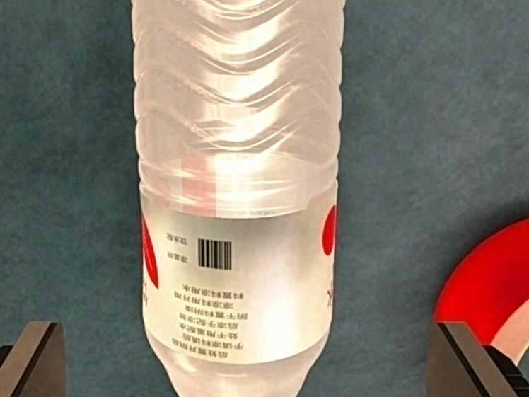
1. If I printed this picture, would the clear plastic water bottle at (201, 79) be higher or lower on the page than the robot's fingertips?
higher
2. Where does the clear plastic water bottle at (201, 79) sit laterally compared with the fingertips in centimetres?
left: 1.2
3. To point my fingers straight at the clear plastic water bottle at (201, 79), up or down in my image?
up
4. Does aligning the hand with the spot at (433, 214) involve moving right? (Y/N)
Y
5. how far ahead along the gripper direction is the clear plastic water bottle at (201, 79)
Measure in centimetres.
3.6
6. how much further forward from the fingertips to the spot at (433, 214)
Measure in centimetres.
10.2
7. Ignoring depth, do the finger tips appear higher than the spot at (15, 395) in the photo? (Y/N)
Y
